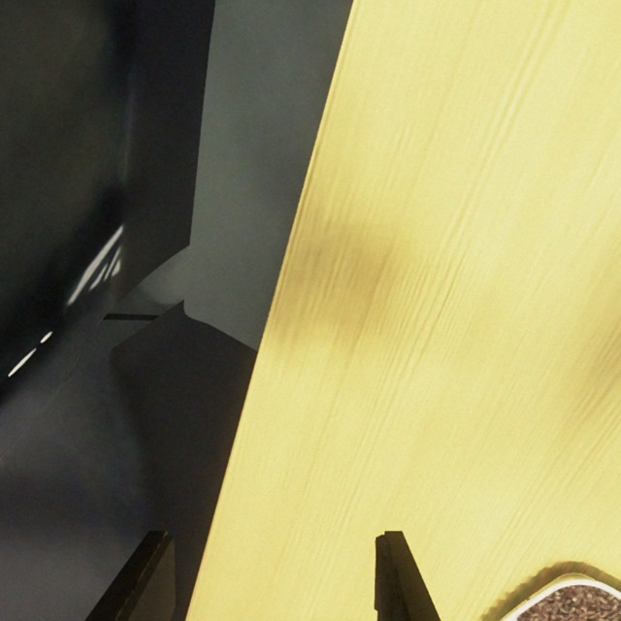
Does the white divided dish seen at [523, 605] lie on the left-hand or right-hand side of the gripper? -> The answer is right.
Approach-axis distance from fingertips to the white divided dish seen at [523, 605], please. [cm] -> Approx. 22.0 cm.
